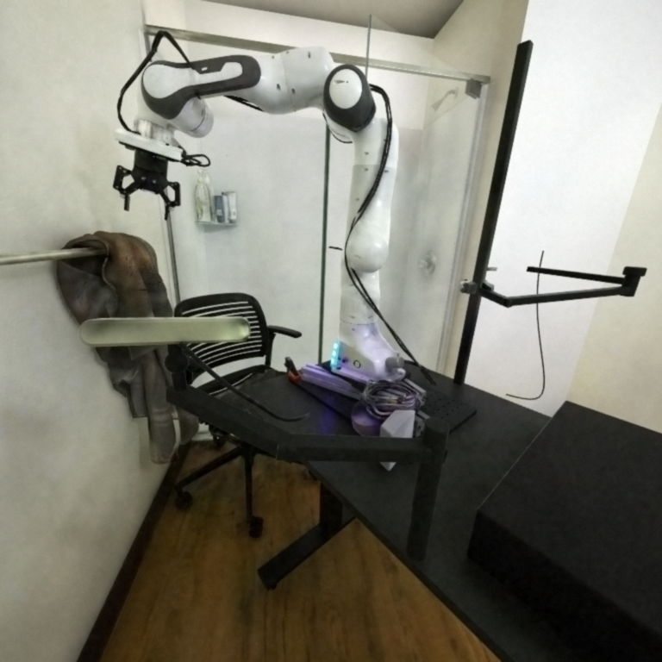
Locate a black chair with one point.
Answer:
[265, 334]

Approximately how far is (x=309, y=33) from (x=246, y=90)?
1.768 metres

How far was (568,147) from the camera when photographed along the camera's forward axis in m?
1.412

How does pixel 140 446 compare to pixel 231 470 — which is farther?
pixel 231 470

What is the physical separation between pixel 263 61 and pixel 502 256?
4.536 ft

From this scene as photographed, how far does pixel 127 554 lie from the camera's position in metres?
1.011

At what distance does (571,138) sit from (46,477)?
2300 millimetres

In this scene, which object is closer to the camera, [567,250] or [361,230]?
[361,230]

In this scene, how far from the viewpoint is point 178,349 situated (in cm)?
35.4

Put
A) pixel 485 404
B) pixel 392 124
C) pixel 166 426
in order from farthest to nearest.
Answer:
pixel 166 426, pixel 485 404, pixel 392 124

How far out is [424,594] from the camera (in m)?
1.034

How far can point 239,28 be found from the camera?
5.787ft

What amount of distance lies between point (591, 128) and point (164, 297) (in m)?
2.017

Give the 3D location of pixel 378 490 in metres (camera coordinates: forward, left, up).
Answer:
(0.534, -0.087, -0.289)

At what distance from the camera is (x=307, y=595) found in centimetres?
101.7

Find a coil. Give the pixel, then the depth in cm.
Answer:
(370,388), 72.4 cm

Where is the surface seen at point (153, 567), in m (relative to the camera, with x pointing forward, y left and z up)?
(1.080, 0.648, -0.866)

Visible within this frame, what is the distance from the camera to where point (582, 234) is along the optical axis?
5.139 feet

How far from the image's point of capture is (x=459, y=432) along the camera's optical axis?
704 mm
